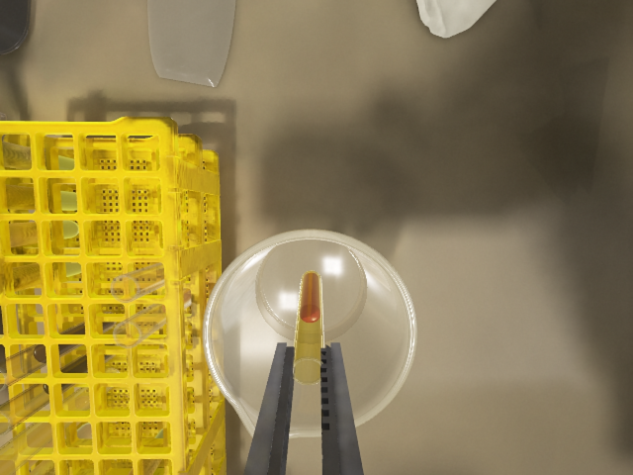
Query: Tell me how wide the tube at (313, 296) is.
Result: My estimate is 11 millimeters.
Query: Please report the distance between the lens and the clear tube at (132, 288).
Result: The clear tube at (132, 288) sits about 135 millimeters away.
